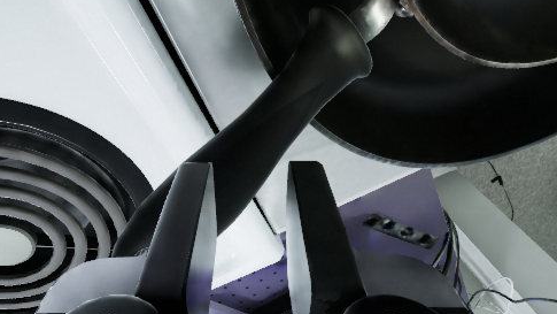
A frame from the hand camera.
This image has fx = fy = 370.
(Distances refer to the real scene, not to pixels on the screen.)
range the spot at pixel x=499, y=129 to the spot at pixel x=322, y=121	12.3 centimeters
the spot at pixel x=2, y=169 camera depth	18.5 centimeters
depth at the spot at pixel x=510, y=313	122.9 centimeters
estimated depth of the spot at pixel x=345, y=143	18.3 centimeters
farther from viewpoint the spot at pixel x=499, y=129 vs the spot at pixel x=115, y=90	the spot at pixel x=499, y=129
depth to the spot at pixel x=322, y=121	17.7 centimeters
